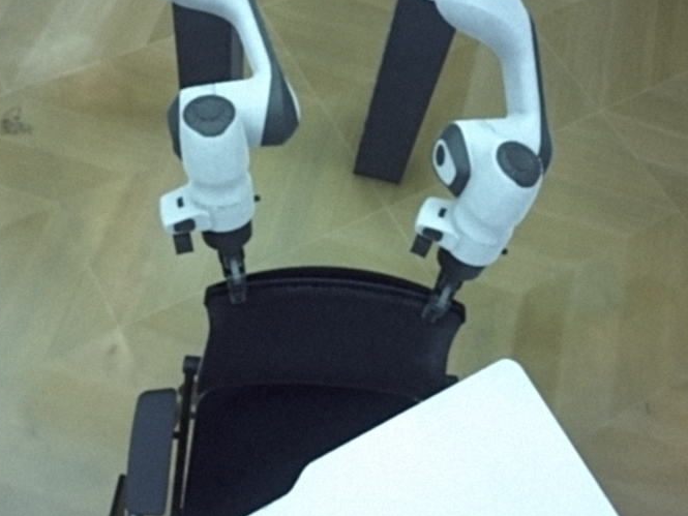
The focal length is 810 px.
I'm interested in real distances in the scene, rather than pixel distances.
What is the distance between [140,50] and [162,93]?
0.175 meters

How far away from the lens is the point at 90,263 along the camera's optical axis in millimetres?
2137

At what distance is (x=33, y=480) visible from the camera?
1.893 m

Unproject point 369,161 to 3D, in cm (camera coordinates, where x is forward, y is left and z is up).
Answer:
(228.2, -7.3, 27.1)

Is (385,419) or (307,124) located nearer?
(385,419)

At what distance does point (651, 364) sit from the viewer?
221.5 cm

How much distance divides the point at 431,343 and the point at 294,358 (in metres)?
0.237

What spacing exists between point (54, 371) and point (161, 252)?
405 mm

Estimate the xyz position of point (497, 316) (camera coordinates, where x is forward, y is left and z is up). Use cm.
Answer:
(221.8, -41.7, -16.0)

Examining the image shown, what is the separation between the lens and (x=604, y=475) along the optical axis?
206.7 centimetres

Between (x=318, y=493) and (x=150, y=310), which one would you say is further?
(x=150, y=310)

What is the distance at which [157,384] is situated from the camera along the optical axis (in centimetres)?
202.4

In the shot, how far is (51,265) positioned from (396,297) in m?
1.169

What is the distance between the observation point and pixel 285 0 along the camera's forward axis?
2.605 meters

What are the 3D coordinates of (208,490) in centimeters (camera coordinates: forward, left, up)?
(147.7, 24.3, -41.8)

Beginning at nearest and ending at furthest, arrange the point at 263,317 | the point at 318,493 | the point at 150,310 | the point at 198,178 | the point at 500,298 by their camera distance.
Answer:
the point at 198,178 < the point at 318,493 < the point at 263,317 < the point at 150,310 < the point at 500,298

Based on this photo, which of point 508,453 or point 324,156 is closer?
point 508,453

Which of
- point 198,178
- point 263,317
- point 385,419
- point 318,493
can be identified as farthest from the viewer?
point 385,419

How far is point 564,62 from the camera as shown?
8.666 feet

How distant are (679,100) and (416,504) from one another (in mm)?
1911

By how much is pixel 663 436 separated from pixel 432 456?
1102 mm

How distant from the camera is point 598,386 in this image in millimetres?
2168

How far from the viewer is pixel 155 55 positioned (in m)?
2.449
